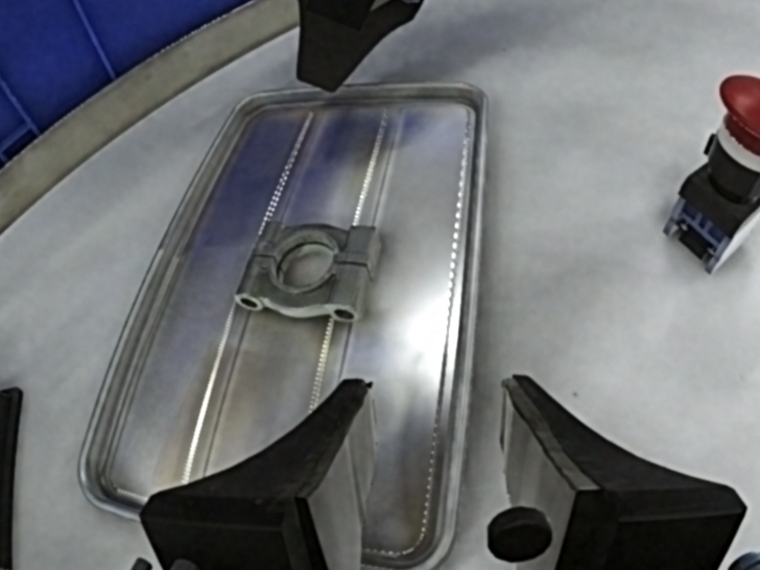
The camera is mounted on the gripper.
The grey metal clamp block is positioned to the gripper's left.
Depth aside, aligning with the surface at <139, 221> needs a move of 15.8 cm to the left and 2.6 cm up.
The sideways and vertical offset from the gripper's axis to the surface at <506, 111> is 4.0 cm to the right and 7.6 cm up.
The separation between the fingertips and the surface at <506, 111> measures 18.5 cm.
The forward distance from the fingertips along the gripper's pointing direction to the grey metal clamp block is 6.2 cm.
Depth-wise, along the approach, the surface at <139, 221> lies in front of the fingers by 12.5 cm.
